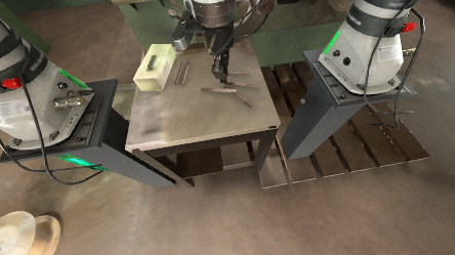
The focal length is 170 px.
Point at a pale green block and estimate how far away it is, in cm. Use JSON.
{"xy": [162, 71], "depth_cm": 58.9}
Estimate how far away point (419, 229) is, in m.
0.926
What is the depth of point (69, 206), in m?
1.066
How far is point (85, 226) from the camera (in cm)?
100.2
